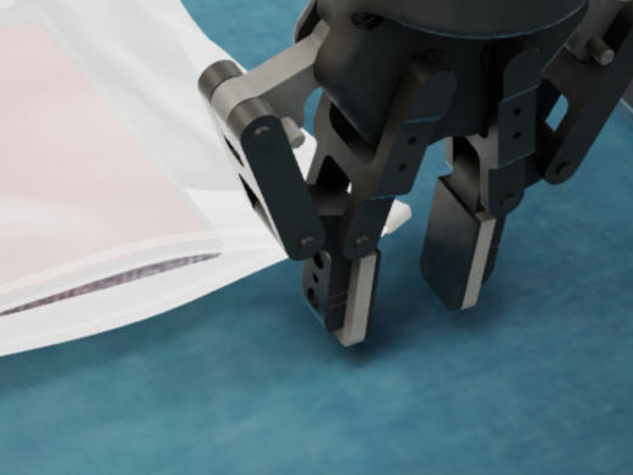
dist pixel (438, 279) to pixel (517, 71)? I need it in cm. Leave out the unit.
9.6
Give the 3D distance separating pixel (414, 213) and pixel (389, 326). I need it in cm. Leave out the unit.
5.3
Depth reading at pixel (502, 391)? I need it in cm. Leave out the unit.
63.5
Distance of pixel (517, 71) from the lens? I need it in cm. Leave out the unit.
56.5
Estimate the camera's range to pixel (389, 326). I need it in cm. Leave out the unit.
64.9
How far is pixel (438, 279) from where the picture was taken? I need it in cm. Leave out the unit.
64.1
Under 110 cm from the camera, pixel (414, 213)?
yep
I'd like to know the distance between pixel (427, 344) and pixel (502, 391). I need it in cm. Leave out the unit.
2.7
